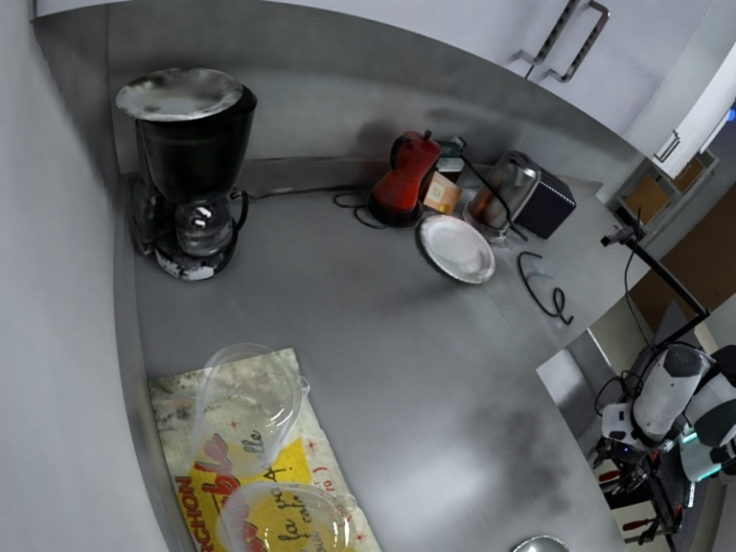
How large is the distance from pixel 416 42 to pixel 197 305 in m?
0.69

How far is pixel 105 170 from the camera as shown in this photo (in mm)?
395

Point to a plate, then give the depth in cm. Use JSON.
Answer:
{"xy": [139, 96], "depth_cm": 33.2}

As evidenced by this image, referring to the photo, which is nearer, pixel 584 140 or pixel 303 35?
pixel 303 35

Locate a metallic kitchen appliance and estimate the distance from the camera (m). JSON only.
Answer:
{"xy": [518, 180], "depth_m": 0.796}

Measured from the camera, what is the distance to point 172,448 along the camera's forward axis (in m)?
0.38

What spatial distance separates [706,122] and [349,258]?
191.2 cm

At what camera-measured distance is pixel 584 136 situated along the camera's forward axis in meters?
1.19

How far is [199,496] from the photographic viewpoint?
13.83 inches

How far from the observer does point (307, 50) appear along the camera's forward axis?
51.2cm

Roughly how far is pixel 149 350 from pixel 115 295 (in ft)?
0.38

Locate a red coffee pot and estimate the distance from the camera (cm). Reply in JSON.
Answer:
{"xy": [399, 187], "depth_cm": 76.6}

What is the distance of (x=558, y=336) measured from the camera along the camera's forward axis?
81.5 centimetres

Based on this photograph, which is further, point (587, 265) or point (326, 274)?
point (587, 265)

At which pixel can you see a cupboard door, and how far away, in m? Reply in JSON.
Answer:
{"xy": [655, 126], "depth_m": 0.665}

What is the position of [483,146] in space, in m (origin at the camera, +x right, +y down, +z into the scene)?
(0.378, -0.425, 0.982)

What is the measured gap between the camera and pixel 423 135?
71.8 centimetres

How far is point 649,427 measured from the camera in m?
0.35

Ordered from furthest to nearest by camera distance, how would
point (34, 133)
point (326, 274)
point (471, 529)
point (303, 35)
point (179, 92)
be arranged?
1. point (326, 274)
2. point (303, 35)
3. point (471, 529)
4. point (179, 92)
5. point (34, 133)

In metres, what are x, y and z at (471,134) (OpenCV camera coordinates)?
(0.317, -0.431, 0.912)

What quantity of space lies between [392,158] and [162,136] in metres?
0.48
